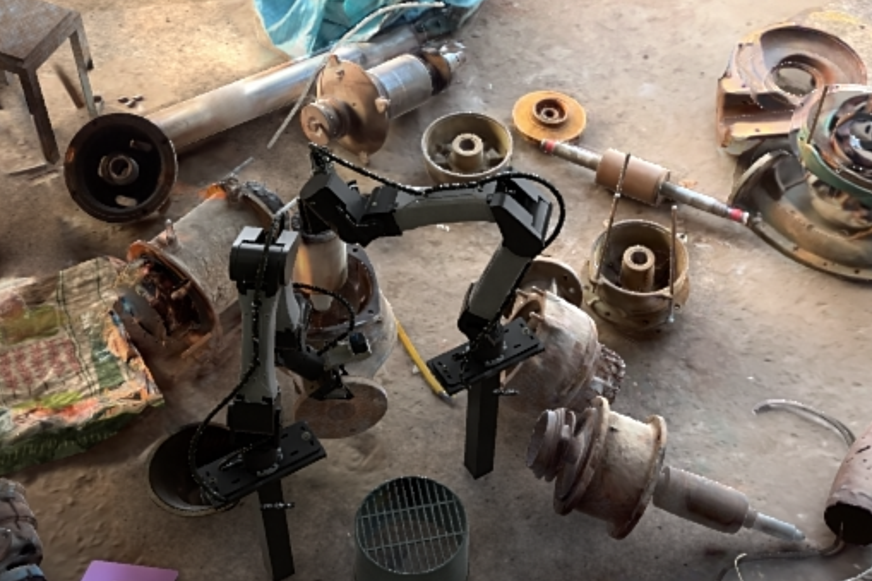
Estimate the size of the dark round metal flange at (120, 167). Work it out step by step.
Physical size ~ 26.2 cm
Opposite edges: (63, 167), (176, 167)
Size in pixels = 176 - 63 = 113 px
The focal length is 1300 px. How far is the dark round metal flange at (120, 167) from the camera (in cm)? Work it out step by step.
Distance = focal length * physical size / size in pixels = 1300 * 26.2 / 113 = 301.4 cm
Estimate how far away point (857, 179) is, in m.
3.000
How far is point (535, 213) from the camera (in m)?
2.115
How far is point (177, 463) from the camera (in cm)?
266.5
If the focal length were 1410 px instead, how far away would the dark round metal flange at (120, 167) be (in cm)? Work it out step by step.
Distance = focal length * physical size / size in pixels = 1410 * 26.2 / 113 = 326.9 cm
